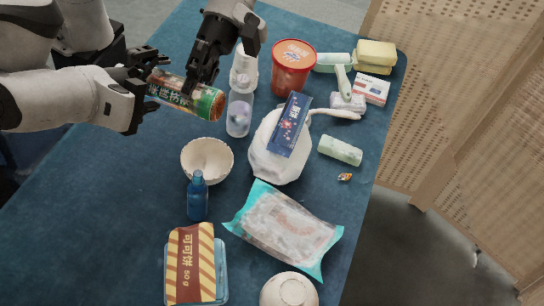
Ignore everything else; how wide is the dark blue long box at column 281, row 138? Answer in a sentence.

The dark blue long box at column 281, row 138 is approximately 5.2 cm in width.

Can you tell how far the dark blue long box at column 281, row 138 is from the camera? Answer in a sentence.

Seen from the camera, the dark blue long box at column 281, row 138 lies at a depth of 101.4 cm.

